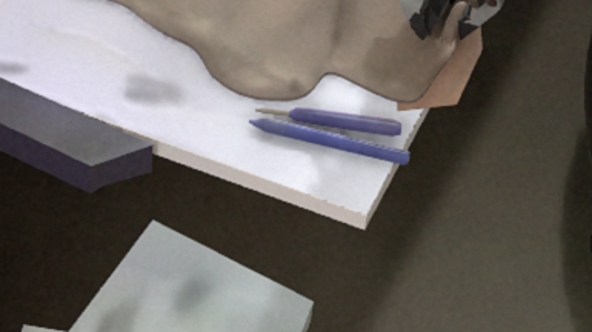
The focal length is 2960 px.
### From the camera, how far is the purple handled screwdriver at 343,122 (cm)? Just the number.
190

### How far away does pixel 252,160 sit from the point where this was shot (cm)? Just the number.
189

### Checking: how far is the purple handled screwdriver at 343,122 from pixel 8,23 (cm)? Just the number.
23

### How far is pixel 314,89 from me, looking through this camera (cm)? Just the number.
192

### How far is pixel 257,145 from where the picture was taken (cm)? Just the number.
189

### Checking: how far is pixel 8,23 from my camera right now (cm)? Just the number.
194

